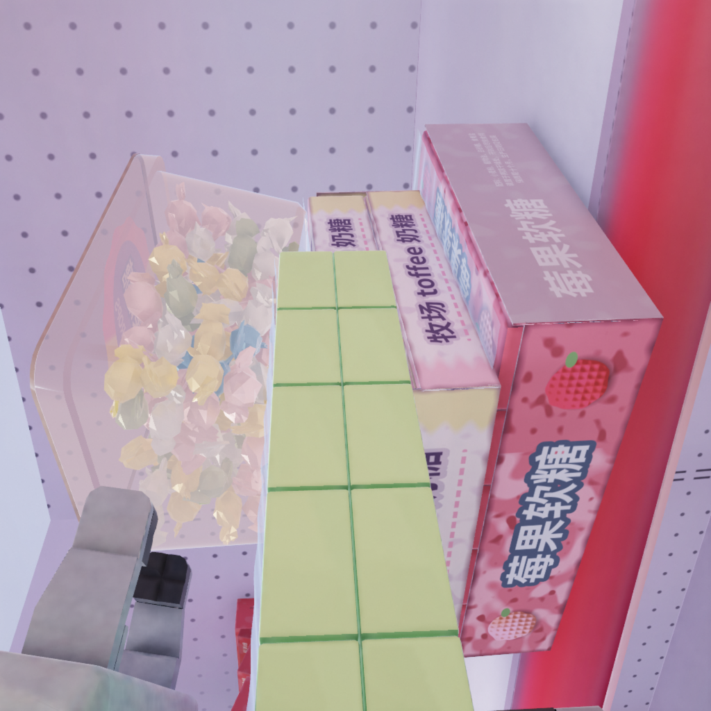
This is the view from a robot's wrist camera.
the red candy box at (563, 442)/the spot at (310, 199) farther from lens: spot at (310, 199)
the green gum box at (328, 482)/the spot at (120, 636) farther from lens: spot at (120, 636)
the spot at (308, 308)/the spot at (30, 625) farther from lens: spot at (30, 625)
